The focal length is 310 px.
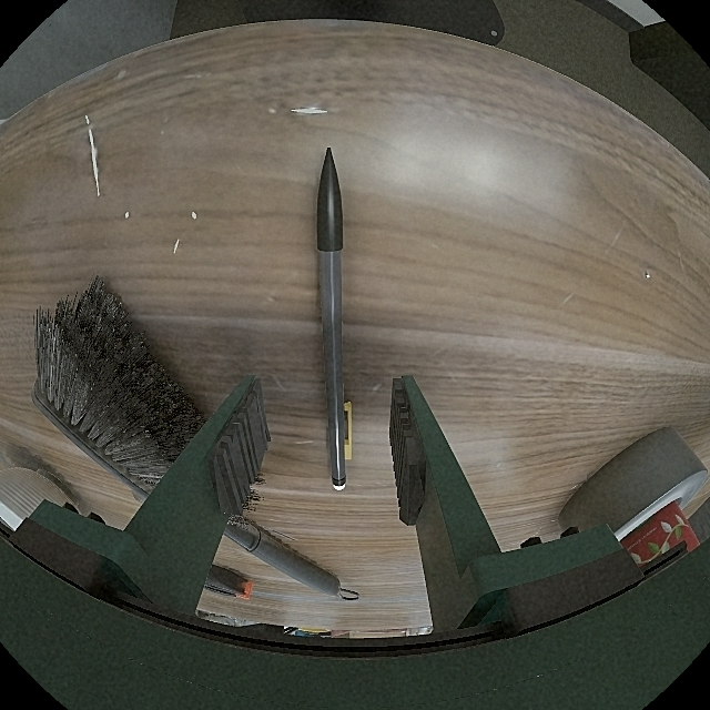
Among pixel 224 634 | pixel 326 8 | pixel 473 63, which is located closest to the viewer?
pixel 224 634

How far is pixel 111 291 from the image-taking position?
0.10 metres

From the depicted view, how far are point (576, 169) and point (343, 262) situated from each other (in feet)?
0.31

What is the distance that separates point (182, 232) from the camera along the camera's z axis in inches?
3.68

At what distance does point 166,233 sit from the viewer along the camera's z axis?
0.305 ft

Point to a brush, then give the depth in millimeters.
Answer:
[144,437], 98 millimeters

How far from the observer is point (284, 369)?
12.4 cm

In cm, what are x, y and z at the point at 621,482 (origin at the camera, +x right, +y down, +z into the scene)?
(18.6, 8.8, 15.0)

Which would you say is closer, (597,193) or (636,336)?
(597,193)

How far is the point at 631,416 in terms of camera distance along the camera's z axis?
0.481 ft

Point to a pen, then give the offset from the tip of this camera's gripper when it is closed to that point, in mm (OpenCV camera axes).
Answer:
(330, 180), offset (2, -69, -30)

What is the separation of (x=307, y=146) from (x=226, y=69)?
4.1cm

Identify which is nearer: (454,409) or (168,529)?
(168,529)

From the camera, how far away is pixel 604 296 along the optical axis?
0.347 ft

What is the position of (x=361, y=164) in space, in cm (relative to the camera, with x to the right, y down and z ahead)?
(0.2, -5.9, 8.5)

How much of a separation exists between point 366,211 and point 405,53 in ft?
0.18

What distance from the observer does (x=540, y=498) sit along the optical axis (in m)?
0.18

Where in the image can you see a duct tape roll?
(653,465)

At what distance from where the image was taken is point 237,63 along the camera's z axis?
0.210 ft

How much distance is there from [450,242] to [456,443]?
98mm
